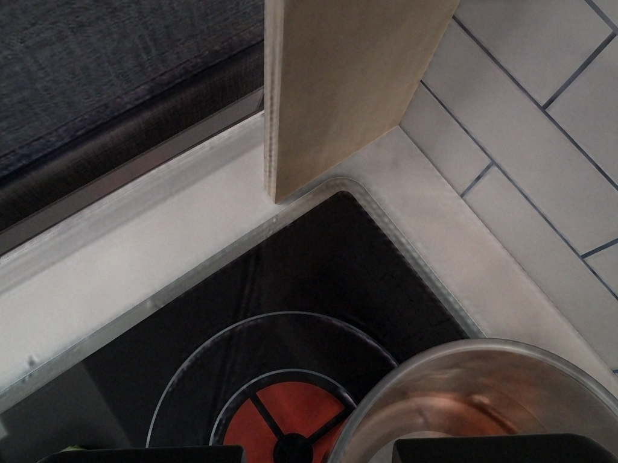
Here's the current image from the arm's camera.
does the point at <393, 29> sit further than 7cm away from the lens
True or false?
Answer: true
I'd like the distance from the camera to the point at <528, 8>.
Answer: around 15cm
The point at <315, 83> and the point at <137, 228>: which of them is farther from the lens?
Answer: the point at <137, 228>
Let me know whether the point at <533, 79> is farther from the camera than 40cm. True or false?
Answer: false
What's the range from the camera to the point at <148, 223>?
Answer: around 22cm
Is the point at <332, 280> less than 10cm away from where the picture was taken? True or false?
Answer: false
